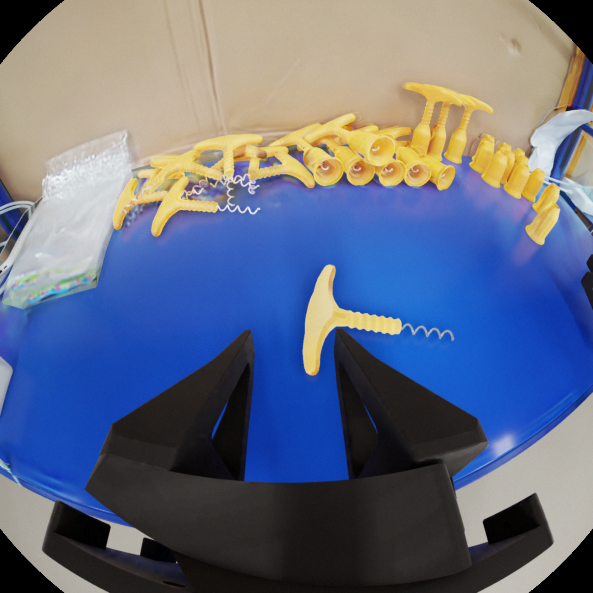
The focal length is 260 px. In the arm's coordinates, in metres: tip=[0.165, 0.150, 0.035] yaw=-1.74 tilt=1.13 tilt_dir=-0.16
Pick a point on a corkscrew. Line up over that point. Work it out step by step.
Corkscrew: pixel (429, 90)
Where the gripper would land: (296, 370)
Error right in the picture ≈ 0.173 m
Error up in the picture ≈ 0.288 m
Picture right, in the arm's axes = (cos(yaw), sin(yaw)) = (cos(-1.74), sin(-1.74)) = (-0.168, -0.986)
Picture up, in the arm's axes = (-sin(yaw), cos(yaw)) = (0.986, -0.168)
Move = error right * picture right + error up * picture up = 0.173 * (-0.168, -0.986) + 0.288 * (0.986, -0.168) = (0.255, -0.219) m
New position = tip + move = (0.165, 0.150) + (0.255, -0.219) = (0.420, -0.069) m
Length of the move = sqrt(0.255^2 + (-0.219)^2) = 0.336 m
Lined up to begin with (within 0.02 m)? 0.336 >= 0.02, so no
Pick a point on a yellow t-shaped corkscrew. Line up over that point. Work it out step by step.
Yellow t-shaped corkscrew: pixel (333, 316)
Where the gripper would land: (296, 370)
Error right in the picture ≈ 0.025 m
Error up in the picture ≈ 0.031 m
Picture right, in the arm's axes = (cos(yaw), sin(yaw)) = (cos(-1.74), sin(-1.74)) = (-0.168, -0.986)
Picture up, in the arm's axes = (-sin(yaw), cos(yaw)) = (0.986, -0.168)
Move = error right * picture right + error up * picture up = 0.025 * (-0.168, -0.986) + 0.031 * (0.986, -0.168) = (0.026, -0.030) m
New position = tip + move = (0.165, 0.150) + (0.026, -0.030) = (0.191, 0.120) m
Length of the move = sqrt(0.026^2 + (-0.030)^2) = 0.040 m
Lined up to begin with (within 0.02 m)? 0.040 >= 0.02, so no
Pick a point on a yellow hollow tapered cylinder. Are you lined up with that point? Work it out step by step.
Yellow hollow tapered cylinder: pixel (495, 170)
Where the gripper would land: (296, 370)
Error right in the picture ≈ 0.295 m
Error up in the picture ≈ 0.249 m
Picture right, in the arm's axes = (cos(yaw), sin(yaw)) = (cos(-1.74), sin(-1.74)) = (-0.168, -0.986)
Picture up, in the arm's axes = (-sin(yaw), cos(yaw)) = (0.986, -0.168)
Move = error right * picture right + error up * picture up = 0.295 * (-0.168, -0.986) + 0.249 * (0.986, -0.168) = (0.196, -0.333) m
New position = tip + move = (0.165, 0.150) + (0.196, -0.333) = (0.361, -0.183) m
Length of the move = sqrt(0.196^2 + (-0.333)^2) = 0.386 m
Lined up (within 0.02 m)? 0.386 >= 0.02, so no
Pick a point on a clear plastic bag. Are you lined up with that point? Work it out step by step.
Clear plastic bag: pixel (47, 268)
Where the gripper would land: (296, 370)
Error right in the picture ≈ -0.277 m
Error up in the picture ≈ 0.090 m
Picture right, in the arm's axes = (cos(yaw), sin(yaw)) = (cos(-1.74), sin(-1.74)) = (-0.168, -0.986)
Picture up, in the arm's axes = (-sin(yaw), cos(yaw)) = (0.986, -0.168)
Move = error right * picture right + error up * picture up = -0.277 * (-0.168, -0.986) + 0.090 * (0.986, -0.168) = (0.135, 0.258) m
New position = tip + move = (0.165, 0.150) + (0.135, 0.258) = (0.300, 0.408) m
Length of the move = sqrt(0.135^2 + 0.258^2) = 0.291 m
Lined up (within 0.02 m)? 0.291 >= 0.02, so no
